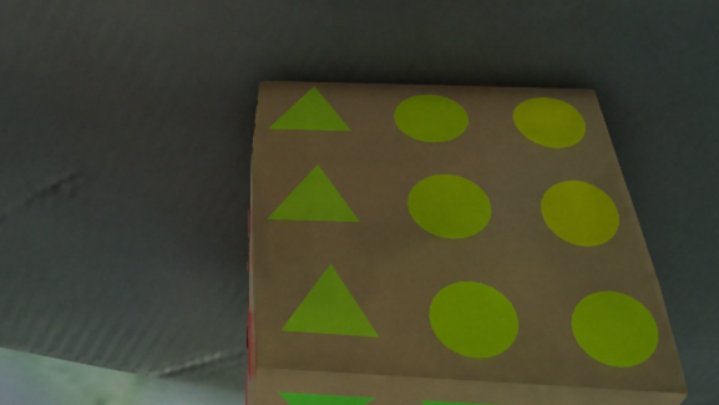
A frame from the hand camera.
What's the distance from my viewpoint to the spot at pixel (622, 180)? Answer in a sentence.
I'd estimate 138 mm.

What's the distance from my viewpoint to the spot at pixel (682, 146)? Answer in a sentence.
I'd estimate 162 mm.

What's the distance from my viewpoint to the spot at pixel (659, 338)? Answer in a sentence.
I'd estimate 121 mm.

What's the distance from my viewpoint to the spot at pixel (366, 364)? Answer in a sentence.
I'd estimate 113 mm.

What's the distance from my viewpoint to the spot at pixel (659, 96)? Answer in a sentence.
I'd estimate 152 mm.

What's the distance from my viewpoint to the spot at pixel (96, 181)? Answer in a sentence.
I'd estimate 169 mm.

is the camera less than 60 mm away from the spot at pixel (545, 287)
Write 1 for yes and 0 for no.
0

